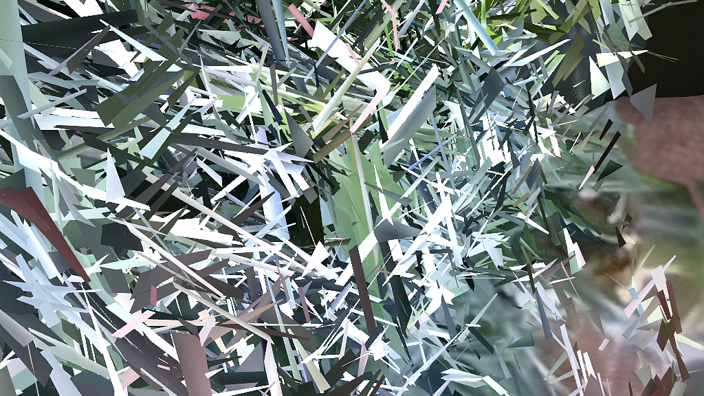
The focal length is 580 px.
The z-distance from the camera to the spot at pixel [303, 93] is 47 cm.
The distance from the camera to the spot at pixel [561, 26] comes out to 67 cm.
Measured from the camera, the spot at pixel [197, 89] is 45 cm away.
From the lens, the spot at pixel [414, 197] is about 52 cm away.
